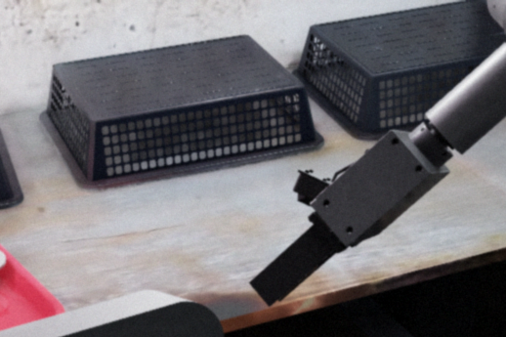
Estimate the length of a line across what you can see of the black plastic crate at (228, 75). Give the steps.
True size: about 41.4 cm
Edges: (46, 132), (304, 85)
Apparent size = sqrt((304 - 46)^2 + (132 - 85)^2) = 262 px
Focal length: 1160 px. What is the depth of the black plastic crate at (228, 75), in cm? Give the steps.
Distance = focal length * true size / apparent size = 1160 * 41.4 / 262 = 183.3 cm
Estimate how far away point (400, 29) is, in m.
1.930
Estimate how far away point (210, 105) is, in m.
1.702
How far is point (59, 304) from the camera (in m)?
1.237
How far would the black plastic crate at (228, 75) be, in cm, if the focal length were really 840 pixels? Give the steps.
Distance = focal length * true size / apparent size = 840 * 41.4 / 262 = 132.7 cm
